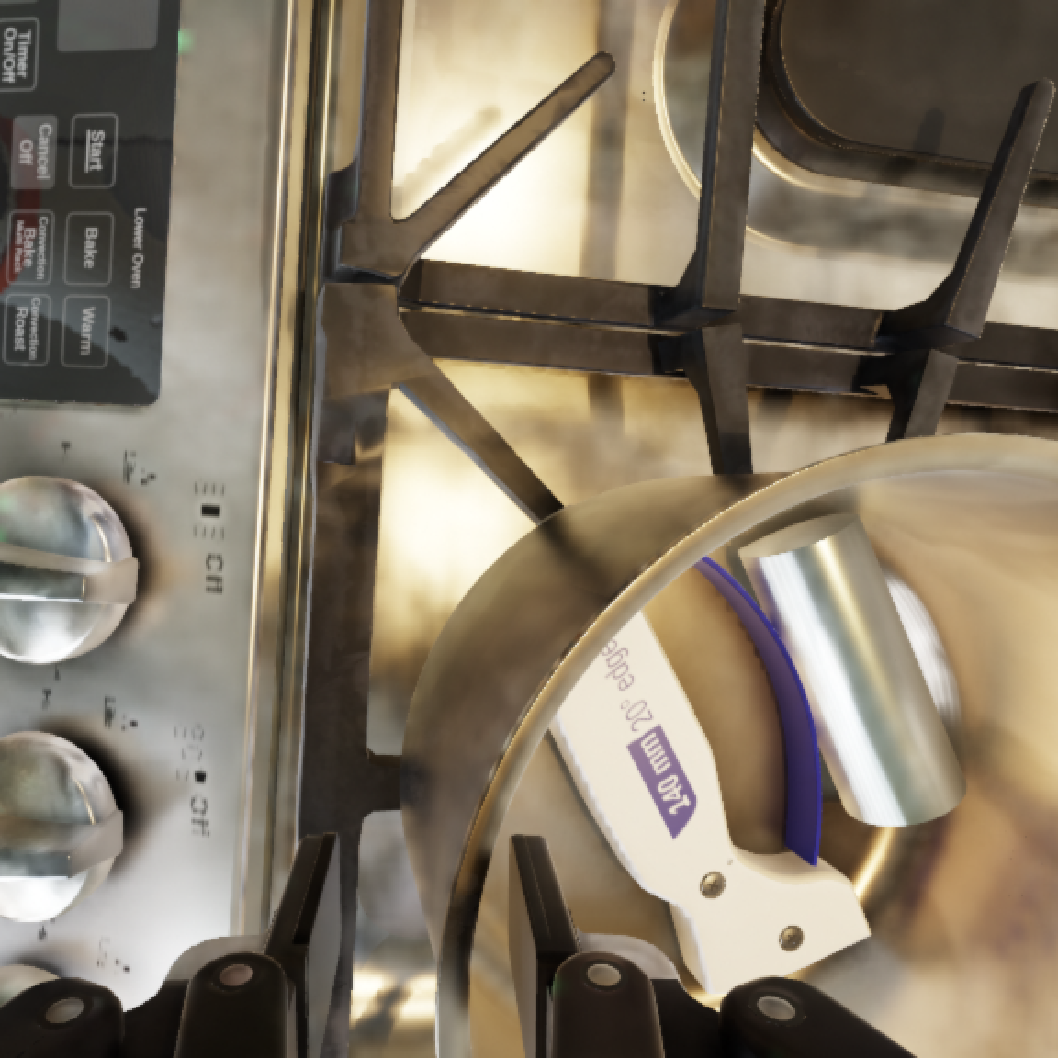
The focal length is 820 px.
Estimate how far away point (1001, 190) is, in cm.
24.2
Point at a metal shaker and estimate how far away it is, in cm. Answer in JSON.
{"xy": [877, 755], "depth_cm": 21.1}
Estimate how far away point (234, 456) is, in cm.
22.3
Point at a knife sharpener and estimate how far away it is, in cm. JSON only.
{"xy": [629, 719], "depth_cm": 21.0}
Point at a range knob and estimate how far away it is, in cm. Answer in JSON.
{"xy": [10, 827], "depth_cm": 21.4}
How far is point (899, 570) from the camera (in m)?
0.224
